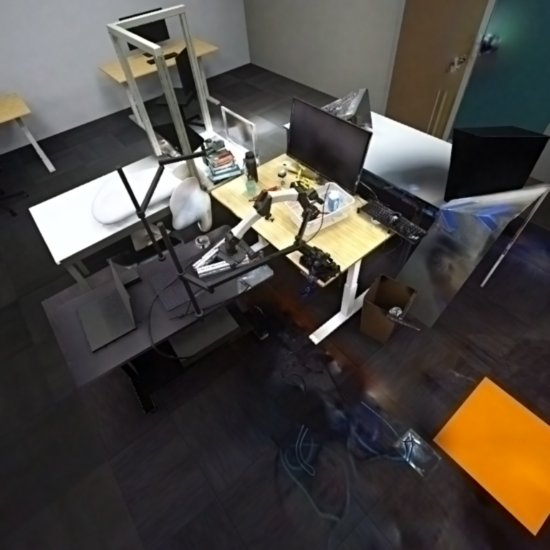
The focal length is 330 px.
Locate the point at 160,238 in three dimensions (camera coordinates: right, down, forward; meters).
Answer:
(-0.943, -0.305, 2.733)

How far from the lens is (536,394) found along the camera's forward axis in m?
2.191

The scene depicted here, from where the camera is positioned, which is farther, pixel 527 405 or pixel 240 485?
pixel 527 405

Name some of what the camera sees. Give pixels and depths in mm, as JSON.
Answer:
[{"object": "laptop", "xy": [113, 317], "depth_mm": 1878}, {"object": "black keyboard", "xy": [404, 227], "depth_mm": 2058}, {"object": "black monitor", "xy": [314, 145], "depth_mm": 2371}]

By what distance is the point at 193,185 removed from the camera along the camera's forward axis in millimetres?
2455

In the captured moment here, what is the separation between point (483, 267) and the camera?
2.878 meters

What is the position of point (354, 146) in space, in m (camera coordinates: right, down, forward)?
(0.503, -0.817, 2.105)

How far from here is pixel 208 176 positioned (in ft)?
8.746

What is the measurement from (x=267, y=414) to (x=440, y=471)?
1089 millimetres

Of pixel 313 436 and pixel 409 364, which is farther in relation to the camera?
pixel 409 364

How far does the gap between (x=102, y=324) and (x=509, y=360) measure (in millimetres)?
2694

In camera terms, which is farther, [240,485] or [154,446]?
[154,446]

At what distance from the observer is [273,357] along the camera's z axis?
2484mm

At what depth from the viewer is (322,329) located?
8.432 ft

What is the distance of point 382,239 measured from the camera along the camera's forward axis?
2.088 metres

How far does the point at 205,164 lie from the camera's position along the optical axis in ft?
9.123

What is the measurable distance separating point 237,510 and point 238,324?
1.185 meters

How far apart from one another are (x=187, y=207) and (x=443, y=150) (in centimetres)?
209.1
